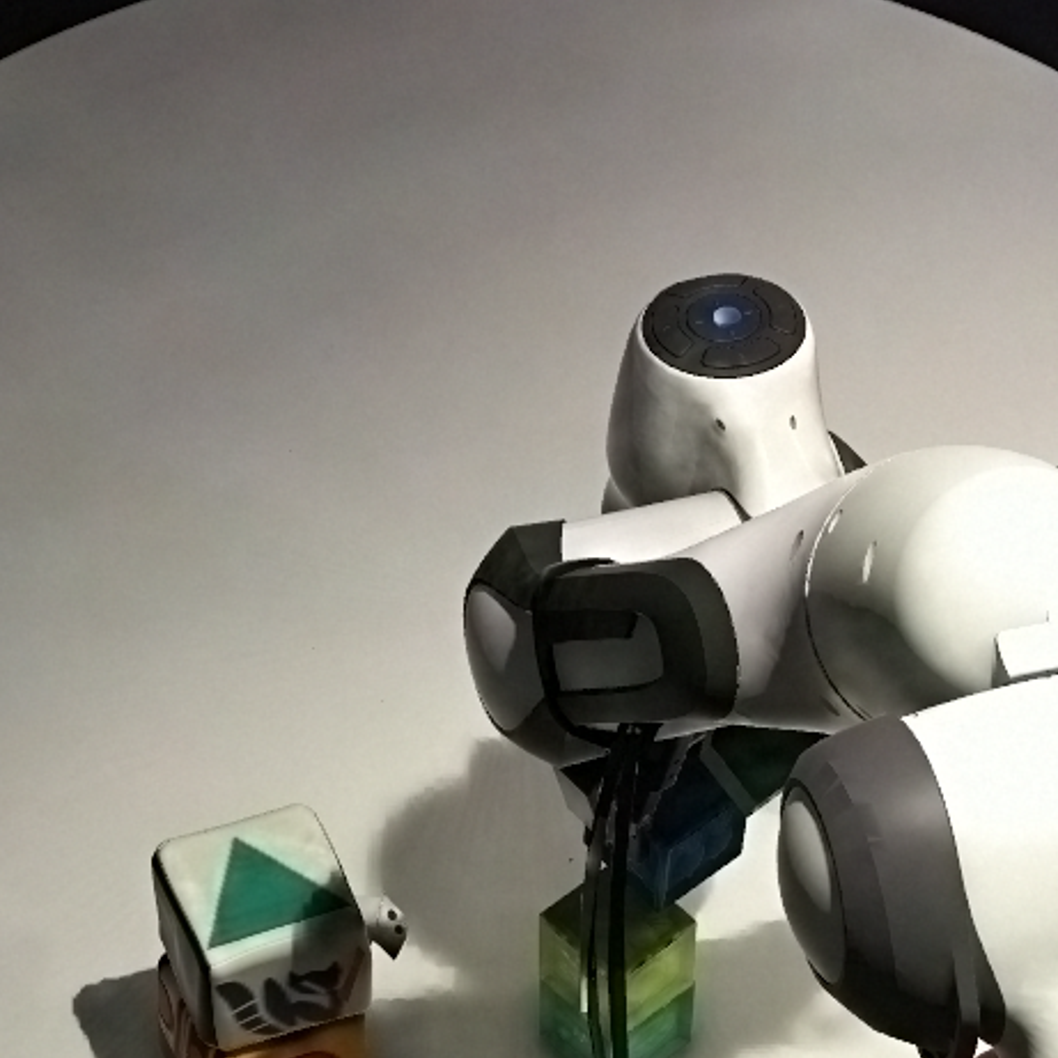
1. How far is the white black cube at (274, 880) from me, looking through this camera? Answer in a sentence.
The distance between the camera and the white black cube at (274, 880) comes out to 2.37 m.
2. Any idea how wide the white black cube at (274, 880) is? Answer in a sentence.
For the white black cube at (274, 880), the width is 0.10 m.
